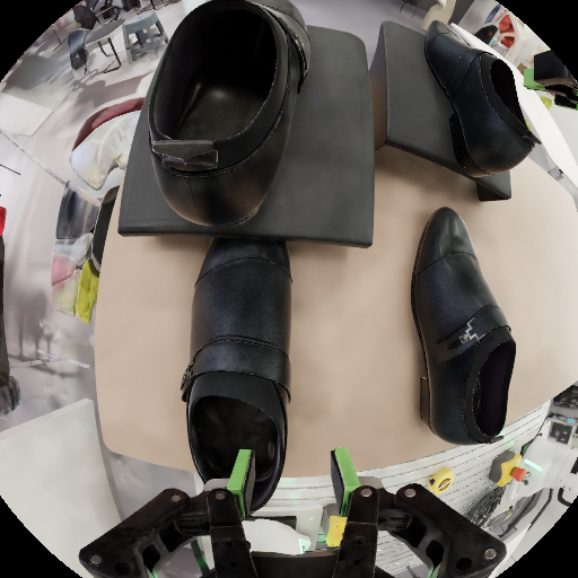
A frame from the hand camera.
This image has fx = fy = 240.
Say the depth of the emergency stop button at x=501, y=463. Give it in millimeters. Approximately 342 millimeters
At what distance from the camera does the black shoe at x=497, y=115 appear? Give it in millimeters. Approximately 129 millimeters
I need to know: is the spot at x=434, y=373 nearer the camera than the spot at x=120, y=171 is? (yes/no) Yes
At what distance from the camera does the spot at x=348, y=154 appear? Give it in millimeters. Approximately 176 millimeters
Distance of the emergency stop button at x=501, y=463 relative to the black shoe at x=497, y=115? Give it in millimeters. Approximately 743 millimeters
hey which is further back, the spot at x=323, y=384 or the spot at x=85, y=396 The spot at x=85, y=396
